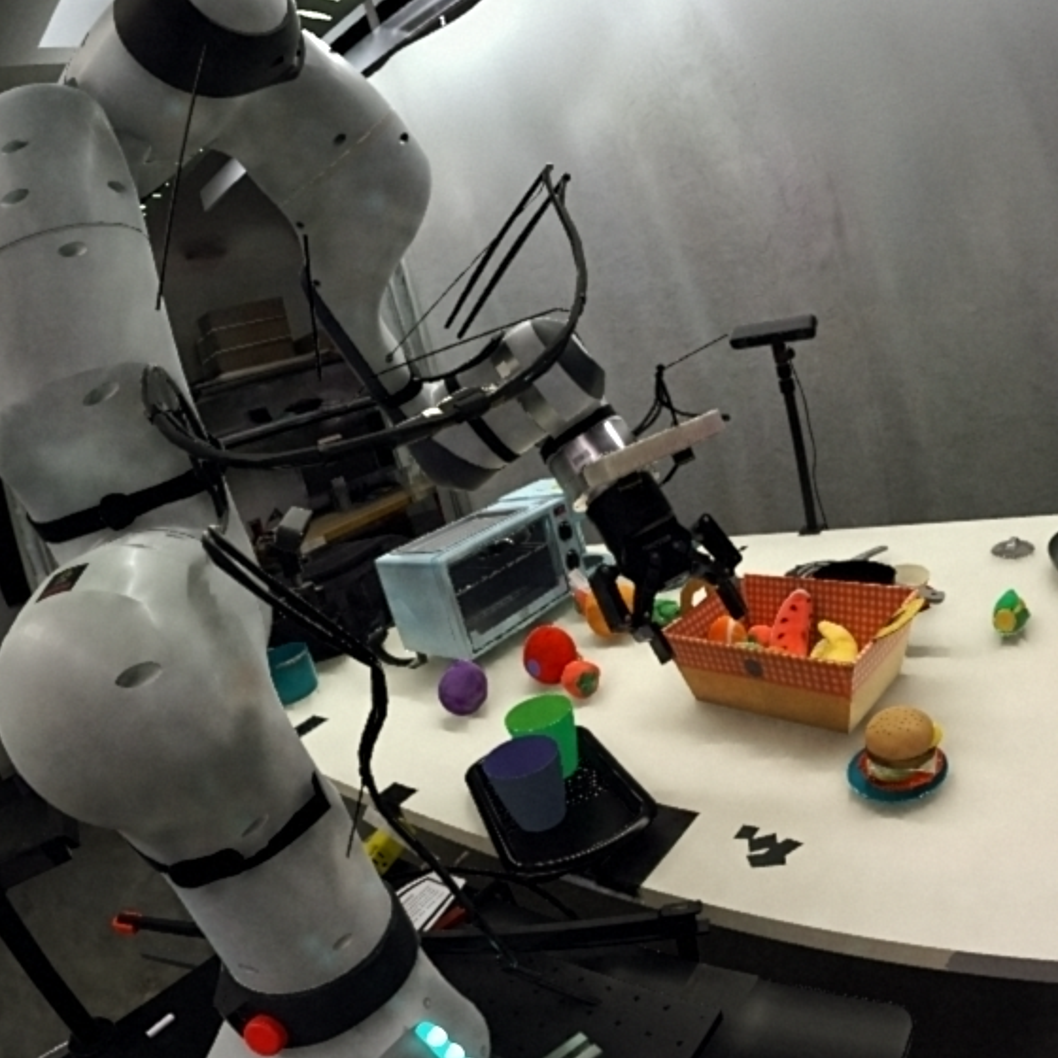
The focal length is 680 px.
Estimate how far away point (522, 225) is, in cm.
184.0
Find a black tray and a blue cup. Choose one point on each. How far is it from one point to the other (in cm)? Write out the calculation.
Black tray: at (603, 788), depth ≈ 67.7 cm
Blue cup: at (529, 781), depth ≈ 61.0 cm
Difference across the image ≈ 8.7 cm
Depth difference = 67.7 - 61.0 = 6.7 cm
Distance = √(difference across the image² + depth difference²) = √(8.7² + 6.7²) = 11.0 cm
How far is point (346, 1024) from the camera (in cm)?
29.7
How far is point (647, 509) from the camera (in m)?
0.59
